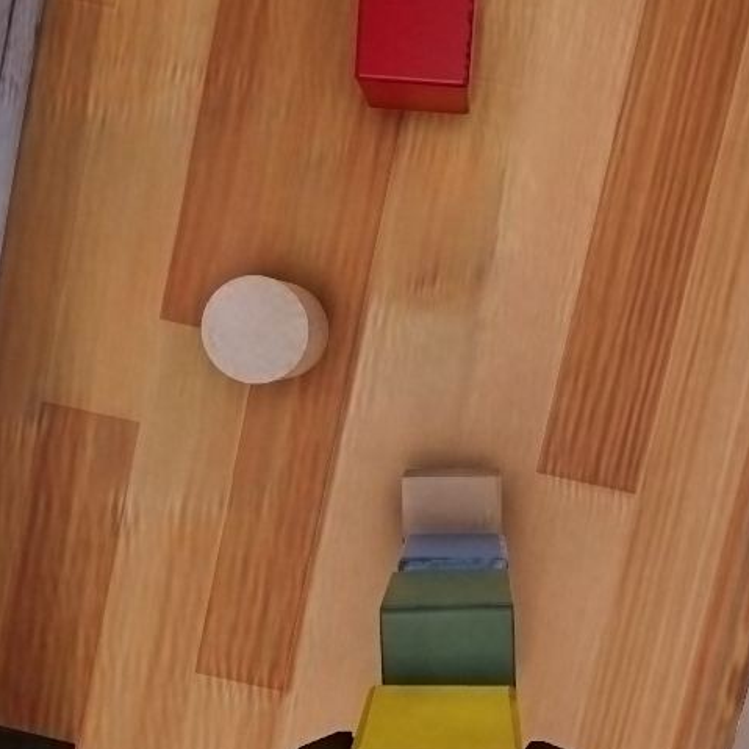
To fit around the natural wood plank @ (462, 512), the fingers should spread 1.8 centimetres.
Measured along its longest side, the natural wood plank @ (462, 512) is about 2.9 centimetres.
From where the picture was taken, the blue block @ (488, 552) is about 21.8 centimetres away.
